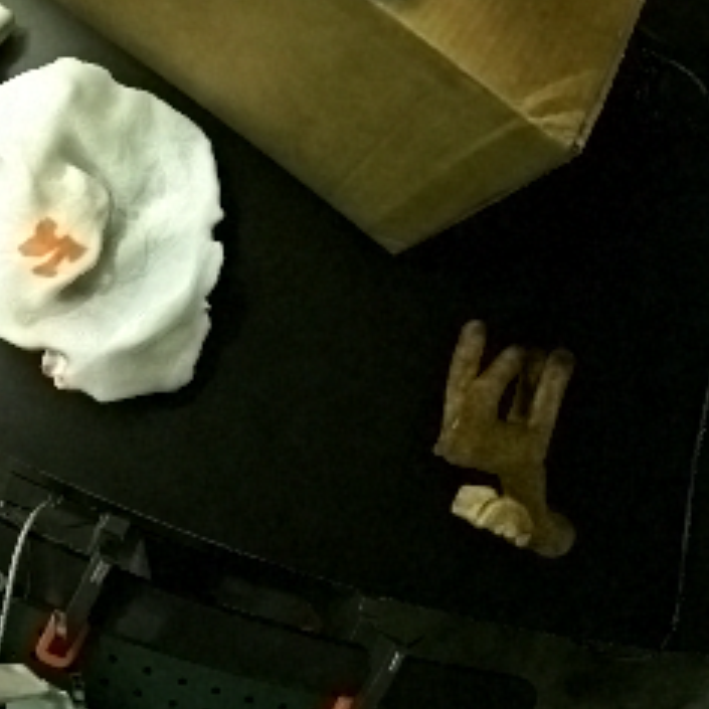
1. Can you tell how far point <704, 644> is from the camera?
About 0.678 meters from the camera.
2. Can you tell how far point <25, 164> is from the camera?
Roughly 0.410 meters.
3. Judge whether point <511, 435> lies more than 0.3 meters away from the camera.
yes
4. So how far is point <704, 644> from point <321, 254>?
I get 0.652 meters.
5. Tell me how far into the scene point <321, 254> sits, measured from the camera.
I'd say 0.552 meters.
6. What is the distance between the camera and point <285, 635>?
0.479 meters or so.
7. camera to point <43, 119> distance pls
I'd estimate 0.422 meters.
